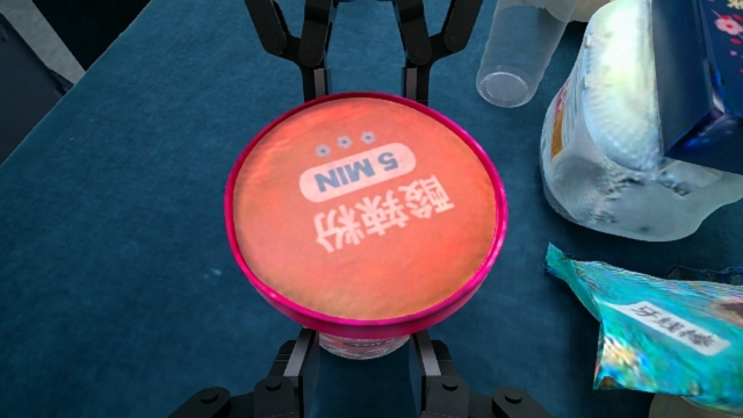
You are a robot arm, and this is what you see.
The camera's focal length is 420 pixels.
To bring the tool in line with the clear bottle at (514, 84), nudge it right.
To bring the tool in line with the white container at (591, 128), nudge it right.
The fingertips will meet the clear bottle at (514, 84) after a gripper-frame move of 12.6 cm right, 12.6 cm up and 21.9 cm forward.
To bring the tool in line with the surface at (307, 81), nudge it left.
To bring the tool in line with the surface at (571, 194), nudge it right.
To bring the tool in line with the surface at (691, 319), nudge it right.
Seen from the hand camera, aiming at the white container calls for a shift up.
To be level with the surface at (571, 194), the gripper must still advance 12.5 cm.
